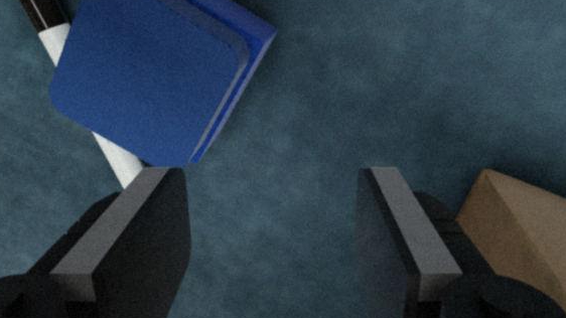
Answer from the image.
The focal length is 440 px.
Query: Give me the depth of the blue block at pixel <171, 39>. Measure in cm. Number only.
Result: 16.0
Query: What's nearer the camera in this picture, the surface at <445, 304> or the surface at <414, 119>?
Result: surface at <445, 304>
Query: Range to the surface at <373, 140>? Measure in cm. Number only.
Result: 23.0
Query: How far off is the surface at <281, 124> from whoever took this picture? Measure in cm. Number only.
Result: 23.3
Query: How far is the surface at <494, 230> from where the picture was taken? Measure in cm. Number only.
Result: 19.7
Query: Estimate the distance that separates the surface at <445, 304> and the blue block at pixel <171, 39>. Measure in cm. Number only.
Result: 14.0
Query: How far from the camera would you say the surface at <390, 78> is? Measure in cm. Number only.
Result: 21.5
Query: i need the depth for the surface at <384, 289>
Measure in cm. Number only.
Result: 6.6
